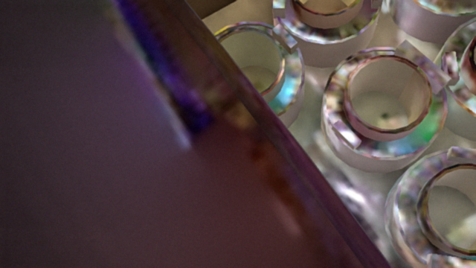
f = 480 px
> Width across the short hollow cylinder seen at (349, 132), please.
2.2 inches
